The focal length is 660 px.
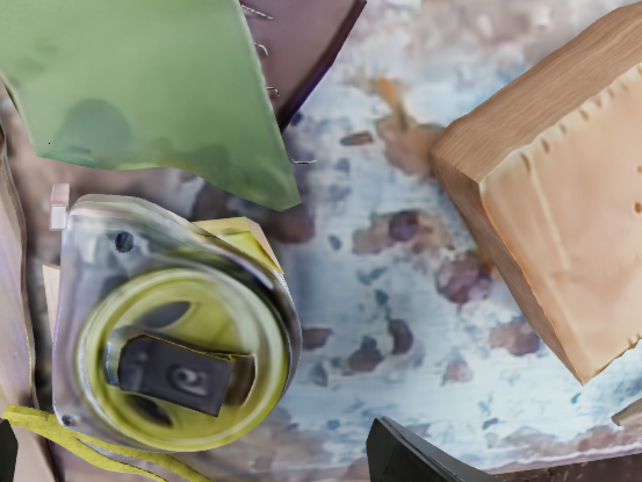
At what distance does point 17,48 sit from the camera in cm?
15.4

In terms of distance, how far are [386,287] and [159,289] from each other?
2.86 inches

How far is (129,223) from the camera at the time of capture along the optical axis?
154 millimetres

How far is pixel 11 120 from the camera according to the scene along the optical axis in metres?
0.166

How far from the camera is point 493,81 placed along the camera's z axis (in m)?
0.184

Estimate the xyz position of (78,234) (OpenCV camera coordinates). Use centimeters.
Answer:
(-5.7, -0.2, 15.1)

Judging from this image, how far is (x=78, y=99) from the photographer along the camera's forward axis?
165mm

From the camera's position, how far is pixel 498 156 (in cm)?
15.3

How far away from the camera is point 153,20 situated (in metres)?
0.159

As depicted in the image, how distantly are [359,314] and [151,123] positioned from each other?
0.276 feet

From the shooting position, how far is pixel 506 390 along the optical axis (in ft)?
0.729

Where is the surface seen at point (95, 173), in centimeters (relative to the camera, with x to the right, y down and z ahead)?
(-6.2, -1.9, 17.5)

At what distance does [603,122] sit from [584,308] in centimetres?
4.9
